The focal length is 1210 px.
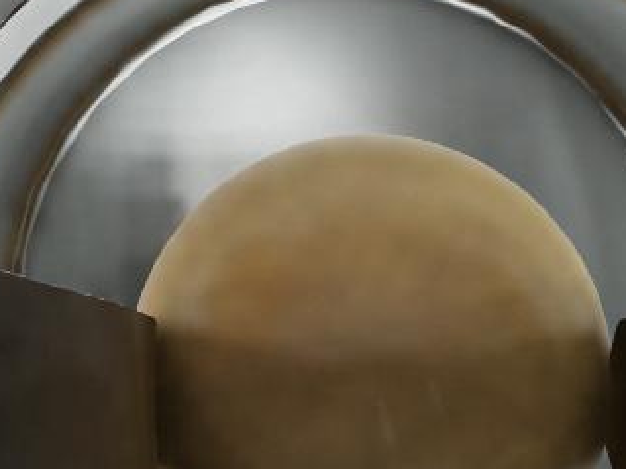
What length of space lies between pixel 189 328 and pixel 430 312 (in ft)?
0.06

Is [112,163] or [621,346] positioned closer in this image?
[621,346]

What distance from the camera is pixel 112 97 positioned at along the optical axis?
14.6 cm

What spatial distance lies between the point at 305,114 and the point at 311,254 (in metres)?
0.06

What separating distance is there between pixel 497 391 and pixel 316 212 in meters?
0.02

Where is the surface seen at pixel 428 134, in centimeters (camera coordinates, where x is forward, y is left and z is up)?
(14.8, -1.4, 1.2)

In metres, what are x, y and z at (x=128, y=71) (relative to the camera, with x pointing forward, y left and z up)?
(0.145, 0.022, 0.020)

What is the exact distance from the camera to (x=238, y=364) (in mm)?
89

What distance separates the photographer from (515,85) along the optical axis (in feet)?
0.48

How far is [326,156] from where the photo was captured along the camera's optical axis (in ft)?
0.33

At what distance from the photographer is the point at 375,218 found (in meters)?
0.09

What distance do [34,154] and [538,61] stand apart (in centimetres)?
6.2

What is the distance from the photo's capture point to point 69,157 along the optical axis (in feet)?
0.48

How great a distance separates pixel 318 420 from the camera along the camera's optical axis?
8.6cm

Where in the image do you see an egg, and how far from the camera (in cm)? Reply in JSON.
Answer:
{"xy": [405, 287], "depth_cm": 8.7}

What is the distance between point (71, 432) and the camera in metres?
0.06
